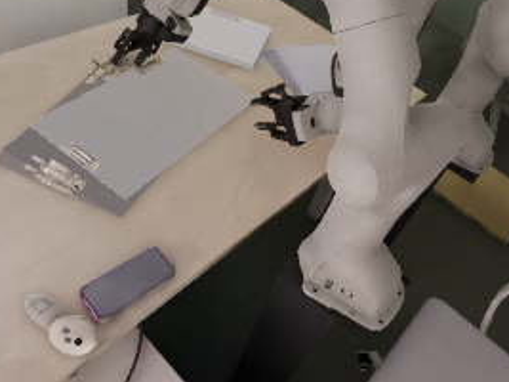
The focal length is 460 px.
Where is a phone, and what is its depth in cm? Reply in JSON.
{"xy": [103, 297], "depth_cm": 79.6}
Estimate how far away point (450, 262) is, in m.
1.95
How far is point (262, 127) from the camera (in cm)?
108.0
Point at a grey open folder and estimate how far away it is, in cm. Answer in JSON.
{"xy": [39, 148], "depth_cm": 100.3}
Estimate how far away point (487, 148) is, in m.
1.19
